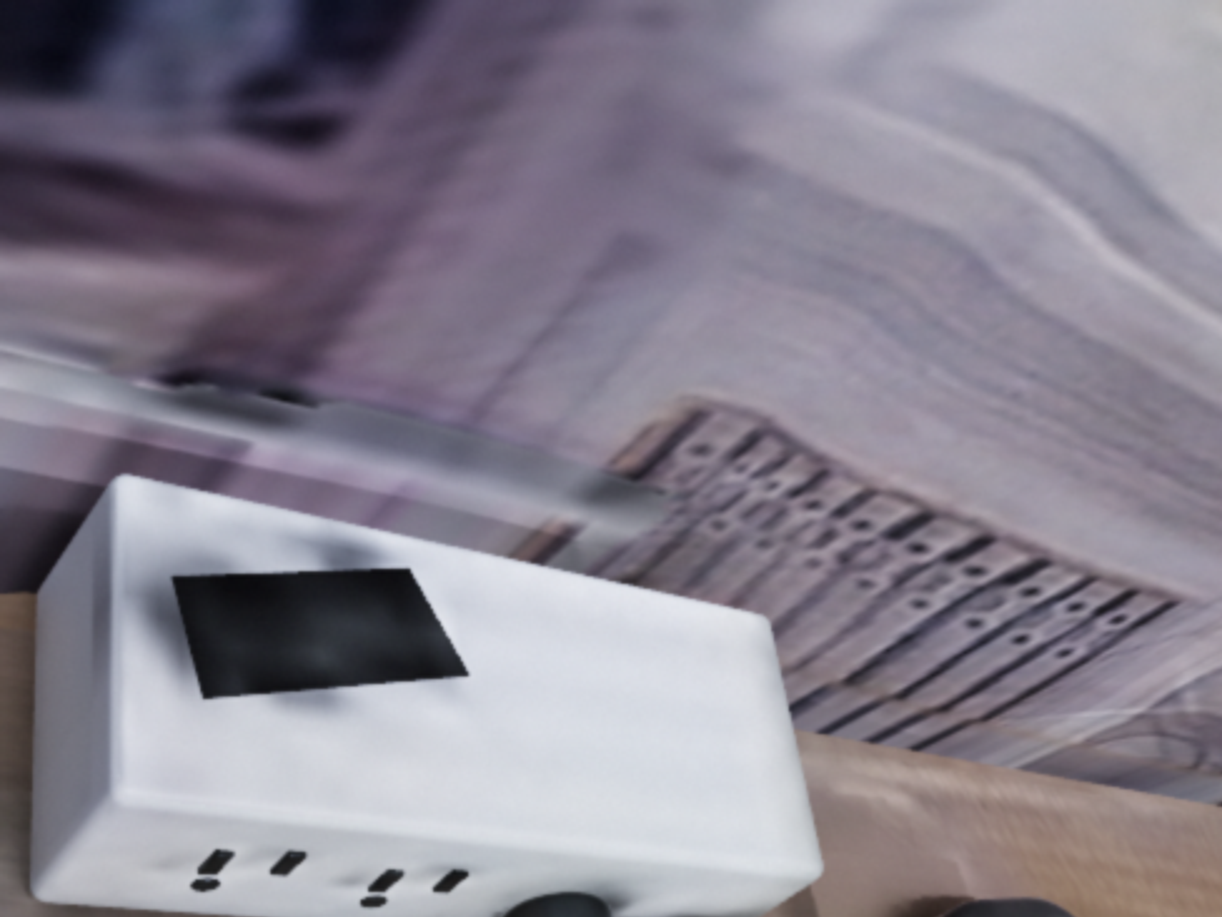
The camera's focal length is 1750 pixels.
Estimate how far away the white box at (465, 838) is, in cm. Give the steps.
Actual size ≈ 14.3 cm
Opposite edges: (30, 838), (815, 838)
Apparent size = 815 - 30 = 785 px
Distance from the camera = focal length × actual size / apparent size = 1750 × 14.3 / 785 = 31.9 cm
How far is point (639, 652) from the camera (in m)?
0.35
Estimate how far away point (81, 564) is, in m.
0.30
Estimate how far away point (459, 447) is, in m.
0.35
